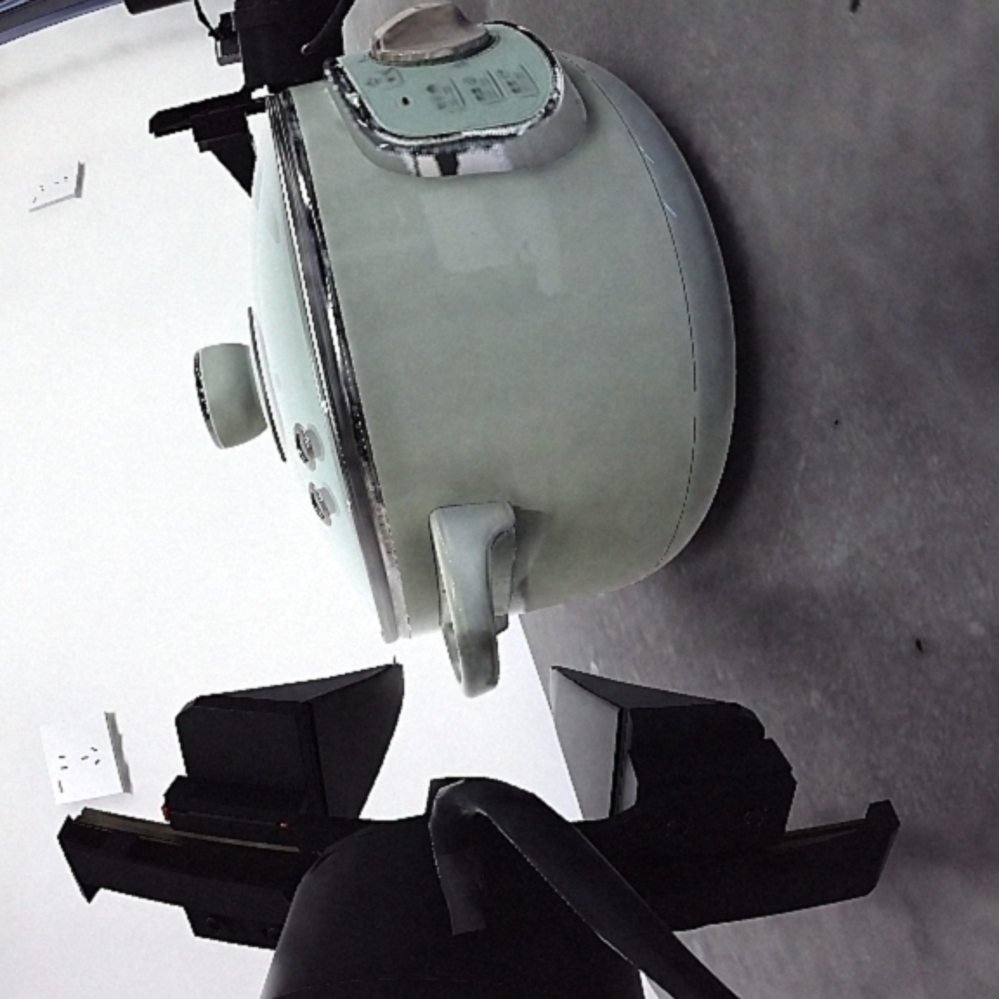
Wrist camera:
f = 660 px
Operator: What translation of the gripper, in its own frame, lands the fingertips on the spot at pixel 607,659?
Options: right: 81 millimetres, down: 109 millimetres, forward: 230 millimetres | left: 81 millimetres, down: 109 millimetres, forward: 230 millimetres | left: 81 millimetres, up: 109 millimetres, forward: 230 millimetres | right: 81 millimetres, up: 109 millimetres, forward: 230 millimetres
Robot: right: 81 millimetres, down: 109 millimetres, forward: 230 millimetres
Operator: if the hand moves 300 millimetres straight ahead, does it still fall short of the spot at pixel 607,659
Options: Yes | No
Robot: No
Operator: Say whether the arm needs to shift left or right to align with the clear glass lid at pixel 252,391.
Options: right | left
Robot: left
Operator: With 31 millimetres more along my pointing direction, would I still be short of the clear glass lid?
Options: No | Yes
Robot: Yes
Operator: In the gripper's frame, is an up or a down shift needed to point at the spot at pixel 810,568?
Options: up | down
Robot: up
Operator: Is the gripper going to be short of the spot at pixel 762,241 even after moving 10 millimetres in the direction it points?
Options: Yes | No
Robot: Yes
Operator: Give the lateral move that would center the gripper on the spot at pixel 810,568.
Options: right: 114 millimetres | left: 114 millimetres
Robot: right: 114 millimetres
